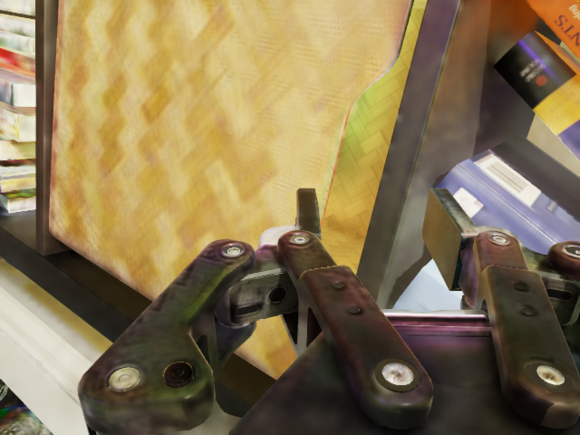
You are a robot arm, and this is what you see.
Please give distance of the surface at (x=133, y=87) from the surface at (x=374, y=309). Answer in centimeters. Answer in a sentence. The direct distance between the surface at (x=133, y=87) and the surface at (x=374, y=309) works out to 31.5 centimeters.
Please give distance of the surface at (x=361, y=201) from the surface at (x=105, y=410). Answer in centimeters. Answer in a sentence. The direct distance between the surface at (x=361, y=201) and the surface at (x=105, y=410) works out to 55.5 centimeters.
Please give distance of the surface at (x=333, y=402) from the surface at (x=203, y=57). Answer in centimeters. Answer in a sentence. The direct distance between the surface at (x=333, y=402) and the surface at (x=203, y=57) works out to 27.3 centimeters.
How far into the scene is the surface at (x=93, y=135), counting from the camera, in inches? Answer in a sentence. The distance from the camera to the surface at (x=93, y=135) is 15.1 inches.
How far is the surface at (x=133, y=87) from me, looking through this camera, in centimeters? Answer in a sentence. In this image, the depth of the surface at (x=133, y=87) is roughly 34.6 centimeters.
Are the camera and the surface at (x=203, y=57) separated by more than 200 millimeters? yes
